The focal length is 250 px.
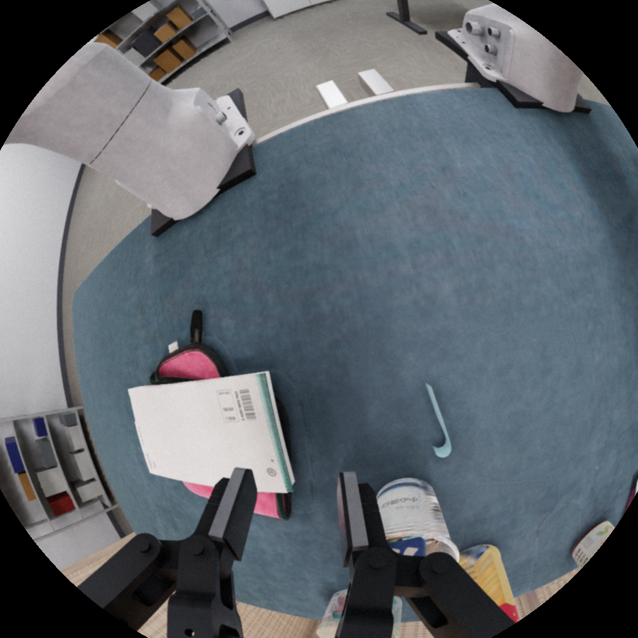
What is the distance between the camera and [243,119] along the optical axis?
237mm

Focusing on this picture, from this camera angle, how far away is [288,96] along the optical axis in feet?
3.62

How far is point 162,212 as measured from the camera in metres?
0.26

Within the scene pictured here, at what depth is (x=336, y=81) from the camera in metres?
1.02

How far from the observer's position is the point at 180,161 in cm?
19.0

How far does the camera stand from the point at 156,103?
0.429ft

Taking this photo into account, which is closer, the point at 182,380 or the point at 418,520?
the point at 418,520

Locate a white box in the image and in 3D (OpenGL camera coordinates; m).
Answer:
[214,416], at (-0.094, -0.088, -0.200)

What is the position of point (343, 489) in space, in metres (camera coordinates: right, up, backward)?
(0.009, -0.064, -0.078)

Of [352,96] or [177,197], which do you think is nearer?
[177,197]

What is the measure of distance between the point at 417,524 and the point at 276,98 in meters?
1.87

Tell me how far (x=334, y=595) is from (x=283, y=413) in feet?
0.94

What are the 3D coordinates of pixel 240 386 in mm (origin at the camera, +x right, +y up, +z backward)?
(-66, -57, -196)

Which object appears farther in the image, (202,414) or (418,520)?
(202,414)

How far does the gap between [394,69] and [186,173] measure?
5.398ft

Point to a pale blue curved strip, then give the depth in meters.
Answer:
(447, 450), 0.164 meters

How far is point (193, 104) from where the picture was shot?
0.16 m

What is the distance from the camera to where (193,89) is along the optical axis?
191mm

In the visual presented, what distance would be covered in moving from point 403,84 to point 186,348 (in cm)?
162.7
